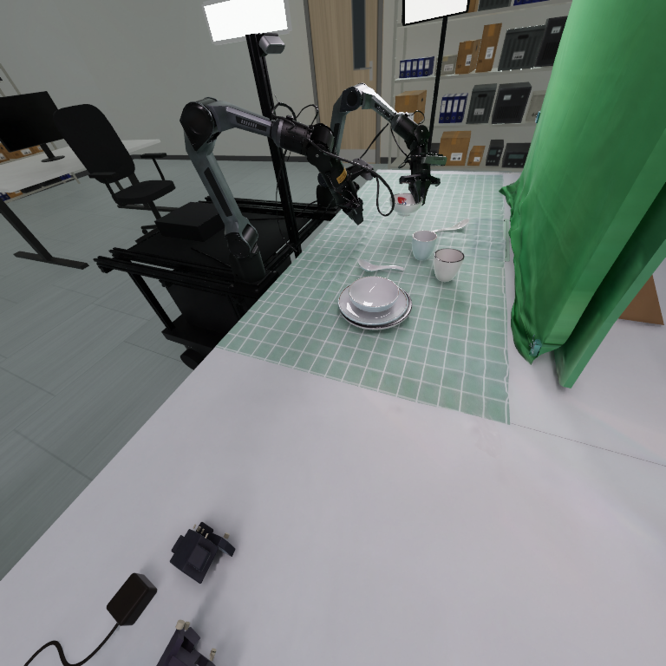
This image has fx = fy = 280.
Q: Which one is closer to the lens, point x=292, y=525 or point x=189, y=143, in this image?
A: point x=292, y=525
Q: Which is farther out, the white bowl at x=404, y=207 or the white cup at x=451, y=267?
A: white bowl
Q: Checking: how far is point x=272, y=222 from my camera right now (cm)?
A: 130.6
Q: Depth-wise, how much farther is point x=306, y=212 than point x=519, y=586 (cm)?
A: 94.2
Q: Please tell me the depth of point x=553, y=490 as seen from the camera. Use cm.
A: 42.2
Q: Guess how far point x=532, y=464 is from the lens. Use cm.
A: 45.0
